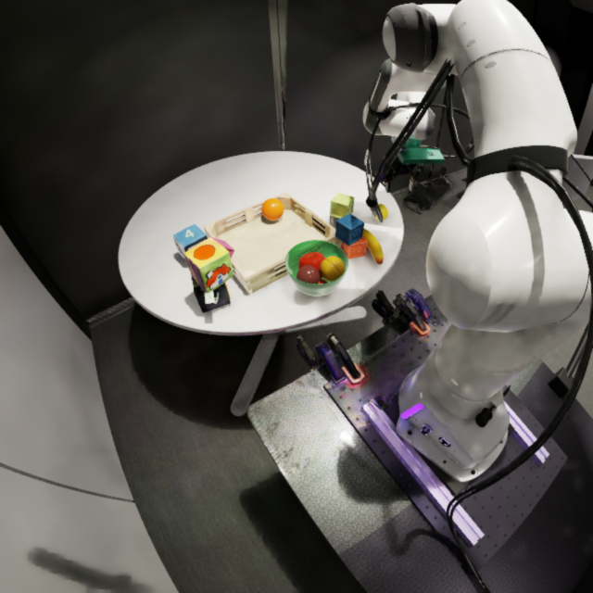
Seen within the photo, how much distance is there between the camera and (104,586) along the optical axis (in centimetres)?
45.6

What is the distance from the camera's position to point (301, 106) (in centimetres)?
143.2

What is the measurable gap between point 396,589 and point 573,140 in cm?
61.9

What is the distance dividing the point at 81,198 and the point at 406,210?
2.199 m

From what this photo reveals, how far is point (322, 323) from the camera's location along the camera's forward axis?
1.572 m

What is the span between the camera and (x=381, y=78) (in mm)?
491

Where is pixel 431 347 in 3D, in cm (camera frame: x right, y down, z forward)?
(27.6, 10.5, 58.2)

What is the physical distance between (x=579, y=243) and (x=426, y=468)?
1.332 feet

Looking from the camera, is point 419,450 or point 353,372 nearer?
point 419,450

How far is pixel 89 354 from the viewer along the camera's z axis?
1425 mm

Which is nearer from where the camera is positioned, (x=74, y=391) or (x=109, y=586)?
(x=109, y=586)

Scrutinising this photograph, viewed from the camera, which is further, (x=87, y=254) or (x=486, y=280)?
(x=87, y=254)

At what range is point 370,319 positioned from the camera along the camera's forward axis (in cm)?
160.5

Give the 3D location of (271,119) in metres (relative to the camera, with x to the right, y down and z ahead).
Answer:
(-0.129, -0.934, 1.430)

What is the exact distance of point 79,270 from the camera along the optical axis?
138.9 centimetres

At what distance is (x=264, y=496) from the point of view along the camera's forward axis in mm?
1053

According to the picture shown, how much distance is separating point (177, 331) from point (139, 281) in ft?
2.730
